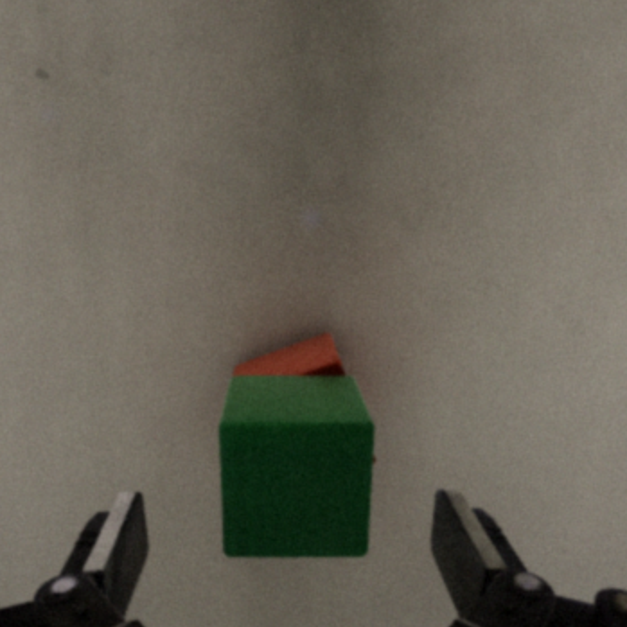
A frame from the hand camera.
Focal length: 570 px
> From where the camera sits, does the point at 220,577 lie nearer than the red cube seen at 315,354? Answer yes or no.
No.
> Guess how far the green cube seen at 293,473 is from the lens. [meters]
0.178 m.
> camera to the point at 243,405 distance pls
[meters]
0.190 m.
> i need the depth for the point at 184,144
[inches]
9.9 in.
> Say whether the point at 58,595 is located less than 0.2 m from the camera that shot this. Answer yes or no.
Yes.
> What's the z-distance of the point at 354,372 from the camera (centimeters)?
27.8 cm.
